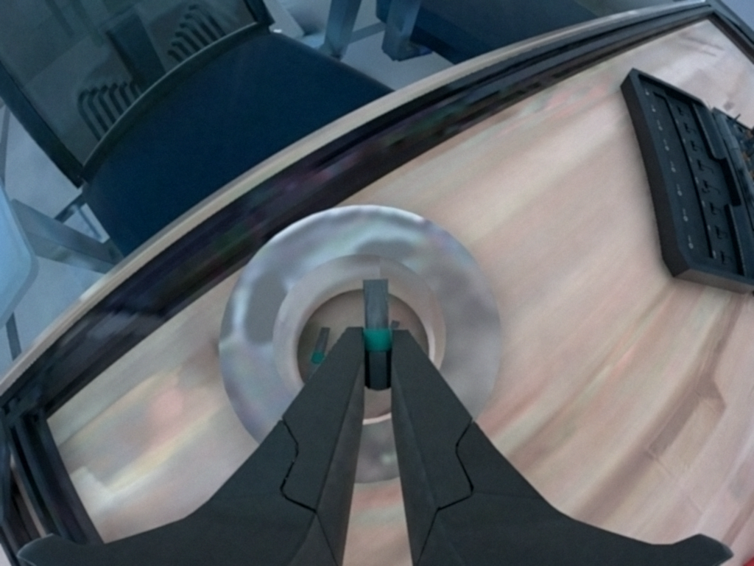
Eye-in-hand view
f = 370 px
**Question:** What is the depth gap between the gripper fingertips and the black tool case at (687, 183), along the approach direction only in inches? Tell me briefly.
**Answer:** 4.5 inches more.

**Question:** Would lining up on the clear round cylinder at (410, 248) mean heading right?
**Answer:** yep

**Question:** hmm, the black tool case... left of my hand or right? Tell me briefly.
**Answer:** Right, as far as I can tell.

